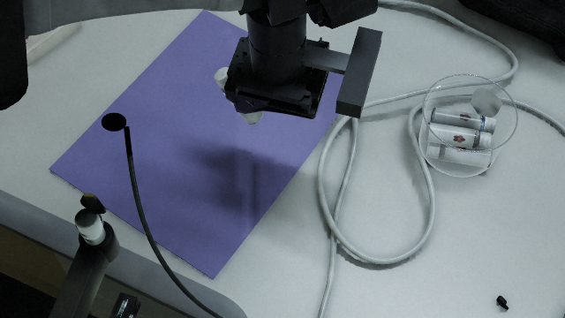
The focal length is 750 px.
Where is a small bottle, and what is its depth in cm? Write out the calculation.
Location: (489, 126)
Edge pixels: (431, 113), (495, 126)
Size in the image = √((495 − 431)² + (126 − 113)²) = 65 px
Real size ≈ 7.8 cm
Distance from the camera = focal length × real size / size in the image = 750 × 7.8 / 65 = 90.0 cm
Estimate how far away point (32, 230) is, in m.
0.904
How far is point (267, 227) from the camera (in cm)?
89.8
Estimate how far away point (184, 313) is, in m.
0.858
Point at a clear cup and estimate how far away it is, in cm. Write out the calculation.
Location: (458, 95)
Edge pixels: (431, 166), (493, 81)
Size in the image = √((493 − 431)² + (166 − 81)²) = 105 px
Real size ≈ 12.8 cm
Distance from the camera = focal length × real size / size in the image = 750 × 12.8 / 105 = 91.4 cm
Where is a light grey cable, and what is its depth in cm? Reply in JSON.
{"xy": [352, 158], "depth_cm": 93.6}
